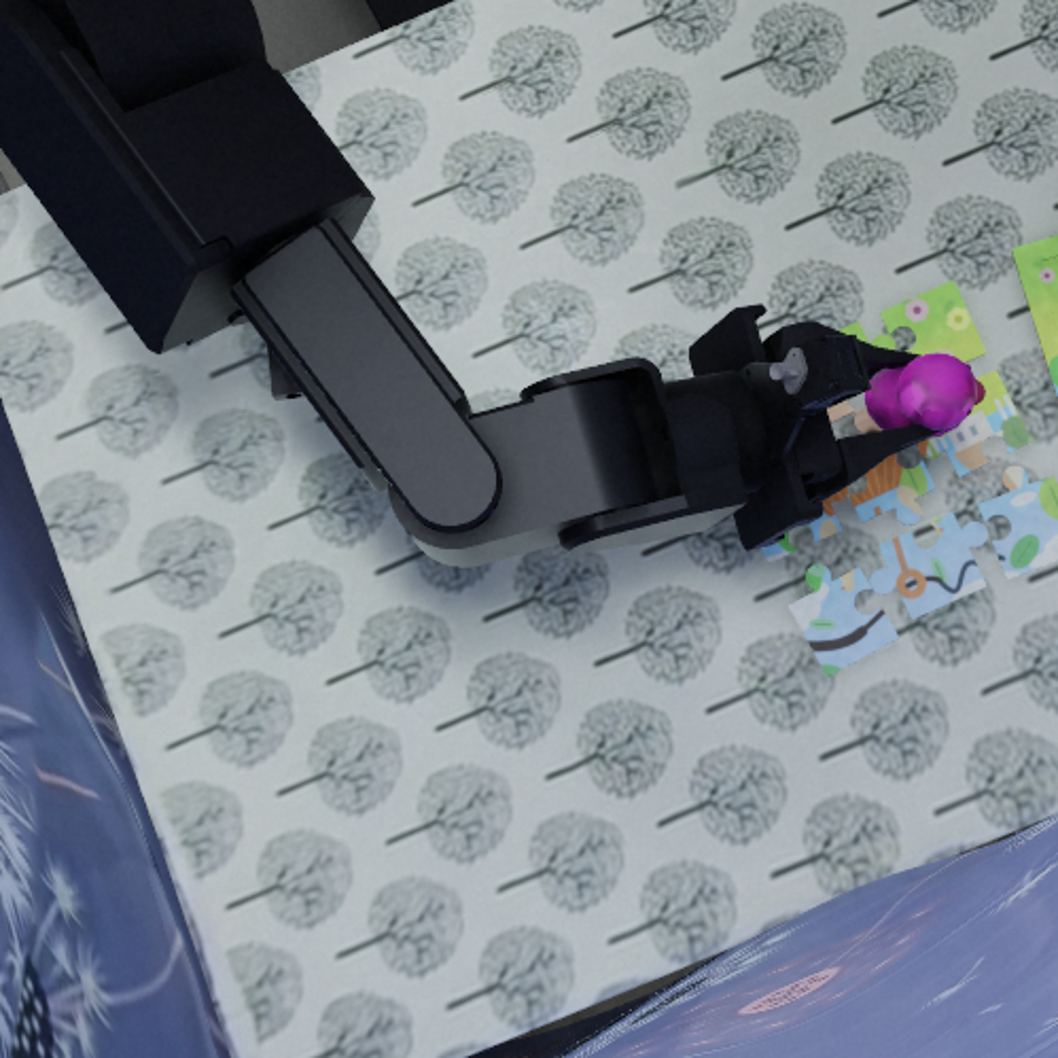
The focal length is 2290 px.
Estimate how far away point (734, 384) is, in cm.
103.3
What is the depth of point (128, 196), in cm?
97.8
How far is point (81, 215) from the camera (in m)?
1.016
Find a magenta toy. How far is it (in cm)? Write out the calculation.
Pixel: (931, 386)
Edge pixels: (870, 417), (977, 379)
Apparent span = √((977 - 870)² + (417 - 379)²) = 114 px
True span ≈ 5.5 cm
Depth = focal length · true span / apparent span = 2290 · 5.5 / 114 = 110.5 cm
